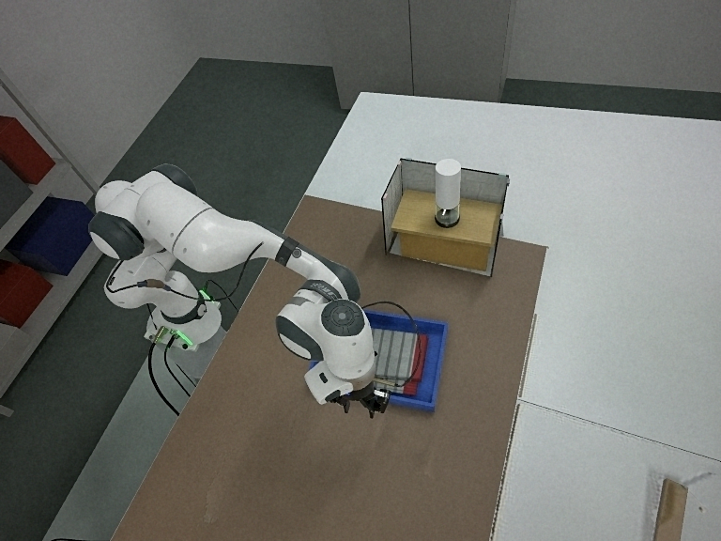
| distance the wooden box at (424, 245) to the grid-patterned enclosure at (485, 194) | 0.2 m |
| depth reading for the wooden box at (424, 245) | 1.3 m |
| the white cylinder at (443, 194) observed depth | 1.2 m |
